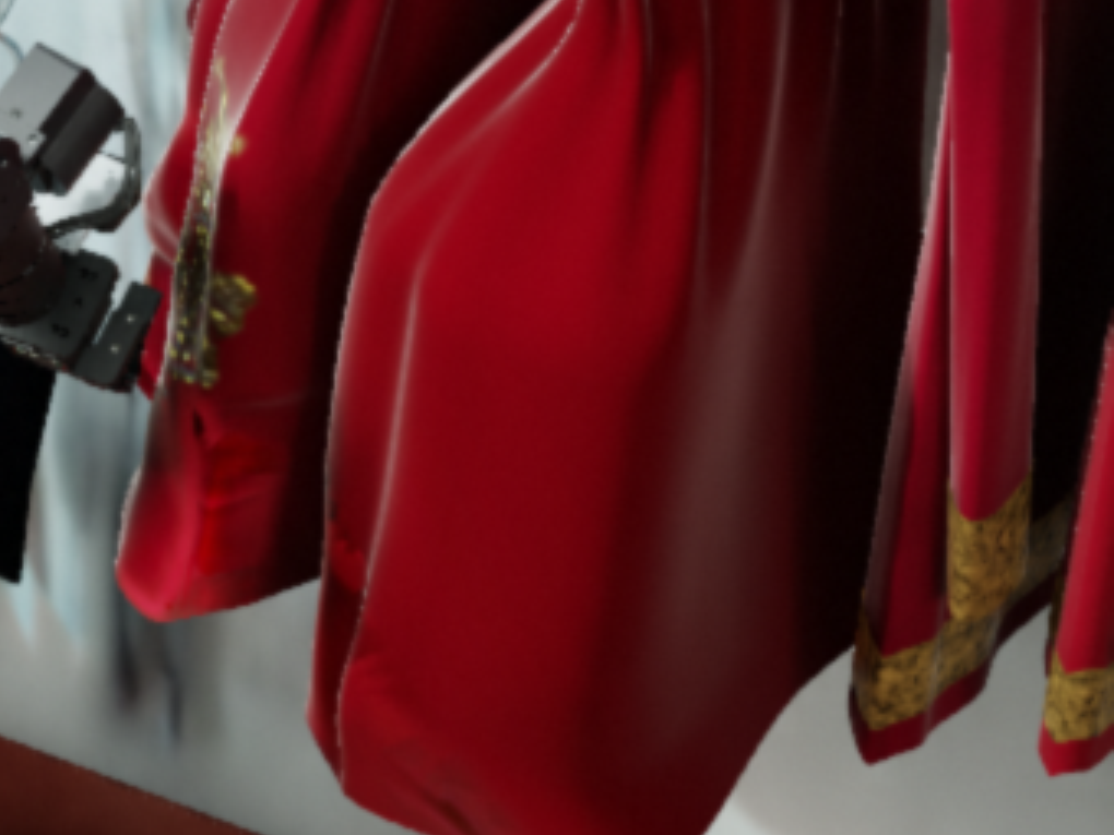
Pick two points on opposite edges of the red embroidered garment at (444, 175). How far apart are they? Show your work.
True size ≈ 46.2 cm
Opposite edges: (148, 180), (920, 169)
Size in pixels = √((920 - 148)² + (180 - 169)²) = 772 px
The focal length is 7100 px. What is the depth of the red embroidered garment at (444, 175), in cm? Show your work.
Distance = focal length × true size / size in pixels = 7100 × 46.2 / 772 = 424.9 cm
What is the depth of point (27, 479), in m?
4.47
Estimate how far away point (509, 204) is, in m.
3.98
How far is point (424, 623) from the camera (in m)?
4.11
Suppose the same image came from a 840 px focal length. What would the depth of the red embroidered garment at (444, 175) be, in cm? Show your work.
Distance = focal length × true size / size in pixels = 840 × 46.2 / 772 = 50.3 cm
